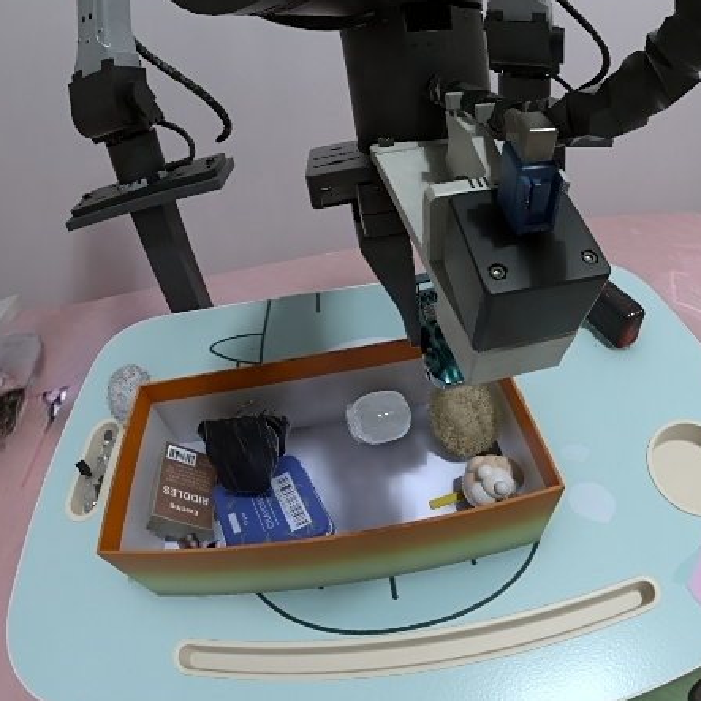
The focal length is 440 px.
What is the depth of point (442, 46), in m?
0.125
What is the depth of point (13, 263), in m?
0.810
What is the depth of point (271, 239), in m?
0.913
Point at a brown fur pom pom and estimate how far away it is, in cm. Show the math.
Pixel: (473, 405)
Edges: (432, 427), (498, 407)
Apparent size = √((498 − 432)² + (427 − 407)²) = 69 px
True size ≈ 4.4 cm
Distance = focal length × true size ÷ apparent size = 440 × 4.4 ÷ 69 = 28.1 cm
